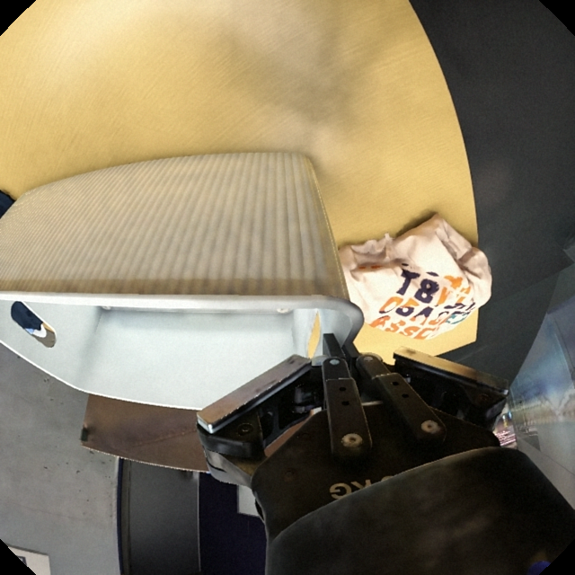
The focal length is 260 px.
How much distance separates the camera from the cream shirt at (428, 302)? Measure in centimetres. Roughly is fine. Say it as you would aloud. Twenty-nine centimetres
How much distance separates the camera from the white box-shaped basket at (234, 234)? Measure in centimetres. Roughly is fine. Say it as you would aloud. Fourteen centimetres
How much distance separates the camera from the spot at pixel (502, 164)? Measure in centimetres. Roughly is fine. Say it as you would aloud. Eighty-seven centimetres
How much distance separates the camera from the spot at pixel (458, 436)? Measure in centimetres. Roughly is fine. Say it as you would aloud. Six centimetres
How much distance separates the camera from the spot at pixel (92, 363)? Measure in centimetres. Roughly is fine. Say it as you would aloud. Thirty-five centimetres
